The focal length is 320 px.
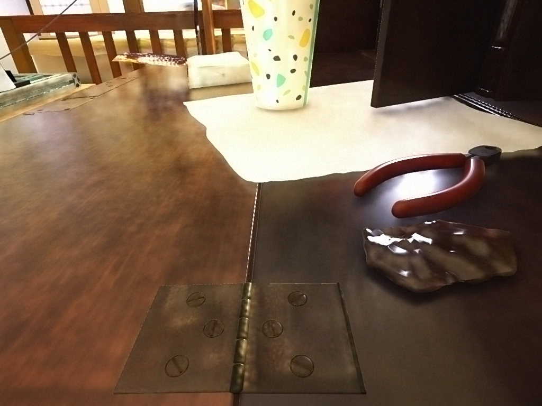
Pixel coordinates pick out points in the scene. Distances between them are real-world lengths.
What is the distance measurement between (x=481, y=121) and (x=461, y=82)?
0.097 m

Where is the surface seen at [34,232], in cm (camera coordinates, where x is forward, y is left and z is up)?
(16.7, 12.5, -1.6)

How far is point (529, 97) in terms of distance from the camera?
1.087 ft

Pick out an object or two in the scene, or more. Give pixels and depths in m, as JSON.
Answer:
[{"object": "small dark scrap", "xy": [442, 260], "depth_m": 0.126}, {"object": "coffee cup", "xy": [285, 22], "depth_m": 0.293}, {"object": "side cutters", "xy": [416, 205], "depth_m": 0.154}]

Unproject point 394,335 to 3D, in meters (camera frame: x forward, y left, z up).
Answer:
(0.103, -0.040, -0.043)

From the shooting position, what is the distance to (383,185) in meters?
0.192

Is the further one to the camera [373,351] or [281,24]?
[281,24]

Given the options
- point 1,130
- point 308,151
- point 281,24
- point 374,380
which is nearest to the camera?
point 374,380

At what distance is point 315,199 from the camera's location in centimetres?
18.0

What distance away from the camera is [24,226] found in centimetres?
17.3

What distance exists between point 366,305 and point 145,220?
4.71 inches

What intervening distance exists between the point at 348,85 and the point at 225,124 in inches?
9.14

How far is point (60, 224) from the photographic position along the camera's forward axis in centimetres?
17.2

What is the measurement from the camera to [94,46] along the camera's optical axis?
136.6 cm

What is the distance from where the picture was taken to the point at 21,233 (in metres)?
0.167

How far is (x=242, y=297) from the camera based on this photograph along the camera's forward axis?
0.383ft

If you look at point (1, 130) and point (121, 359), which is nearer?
point (121, 359)

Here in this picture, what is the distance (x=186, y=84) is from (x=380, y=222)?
1.569 ft
